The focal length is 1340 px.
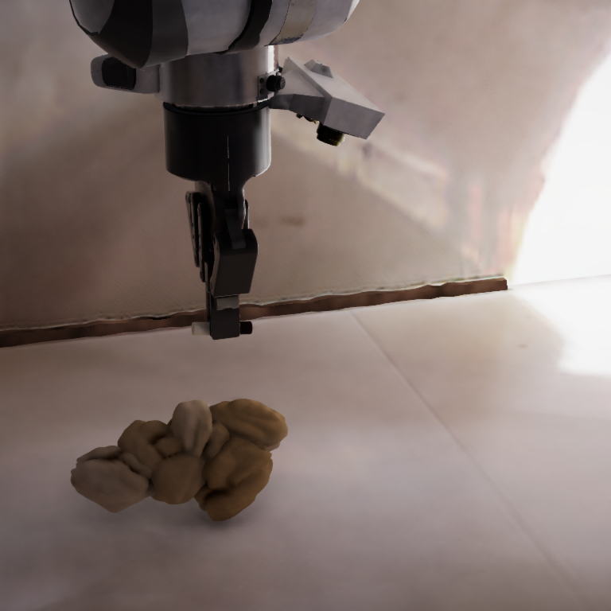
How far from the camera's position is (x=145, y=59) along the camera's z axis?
76.9cm

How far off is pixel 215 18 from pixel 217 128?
14.3cm

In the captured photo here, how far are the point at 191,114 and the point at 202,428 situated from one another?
0.219 m

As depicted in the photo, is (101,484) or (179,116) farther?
(179,116)

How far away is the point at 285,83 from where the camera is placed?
90.6 cm

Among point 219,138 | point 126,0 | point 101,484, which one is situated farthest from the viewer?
point 219,138

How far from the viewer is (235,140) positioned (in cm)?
90.8

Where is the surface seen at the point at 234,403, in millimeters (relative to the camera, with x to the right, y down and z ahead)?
(-45, 62, 843)

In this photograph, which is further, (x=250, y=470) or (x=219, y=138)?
(x=219, y=138)

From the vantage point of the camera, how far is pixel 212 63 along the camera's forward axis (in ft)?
2.882

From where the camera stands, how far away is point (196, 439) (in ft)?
2.694

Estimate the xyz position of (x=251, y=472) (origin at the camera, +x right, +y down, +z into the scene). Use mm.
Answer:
(-33, 103, 826)

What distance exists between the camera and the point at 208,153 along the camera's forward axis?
2.982 feet

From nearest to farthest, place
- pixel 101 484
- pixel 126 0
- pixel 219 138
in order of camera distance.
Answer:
pixel 126 0
pixel 101 484
pixel 219 138

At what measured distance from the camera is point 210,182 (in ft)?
3.010

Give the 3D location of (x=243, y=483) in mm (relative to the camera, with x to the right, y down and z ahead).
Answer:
(-38, 109, 823)

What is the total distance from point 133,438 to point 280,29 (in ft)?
0.862

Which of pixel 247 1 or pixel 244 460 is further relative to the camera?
pixel 244 460

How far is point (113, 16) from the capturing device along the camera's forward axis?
74.9cm

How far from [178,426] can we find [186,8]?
251 millimetres

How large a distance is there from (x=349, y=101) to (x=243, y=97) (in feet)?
0.234

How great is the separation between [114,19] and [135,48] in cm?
2.1

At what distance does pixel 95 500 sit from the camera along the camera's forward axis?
0.808 m
